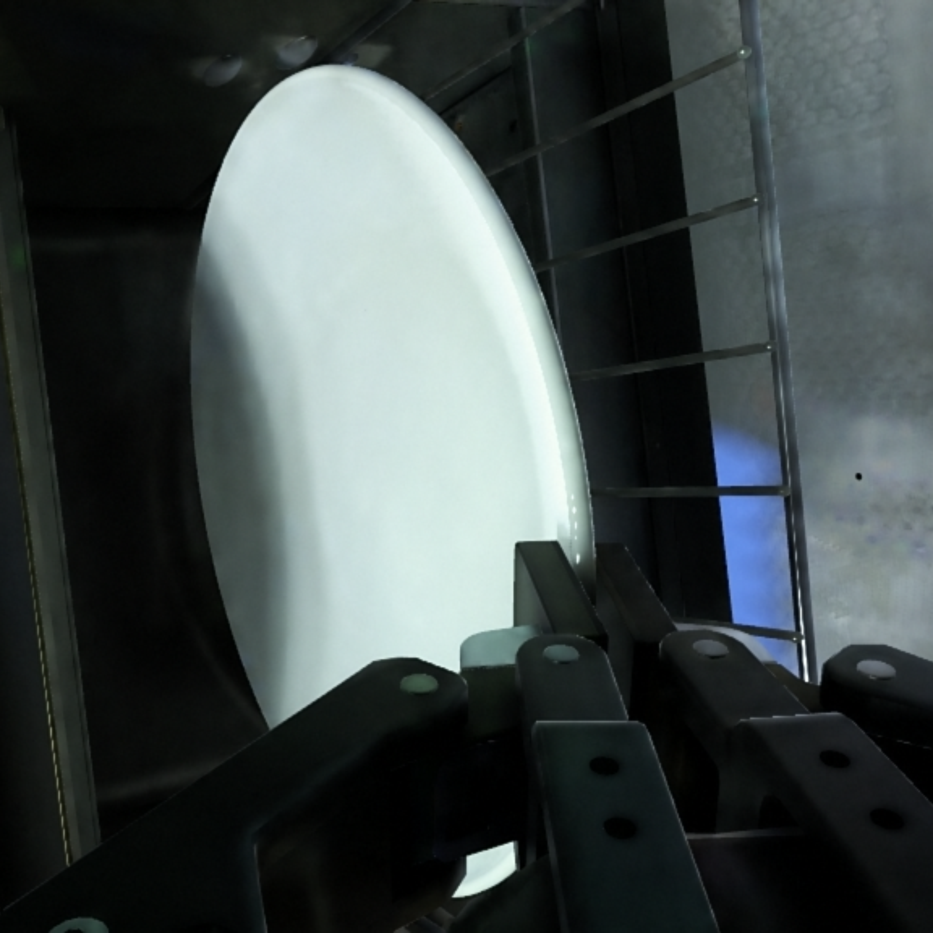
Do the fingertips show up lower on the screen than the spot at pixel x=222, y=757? no
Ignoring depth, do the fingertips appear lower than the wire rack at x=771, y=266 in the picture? yes
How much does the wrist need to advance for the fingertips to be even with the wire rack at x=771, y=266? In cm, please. 1.0
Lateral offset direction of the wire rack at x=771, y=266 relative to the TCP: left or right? right
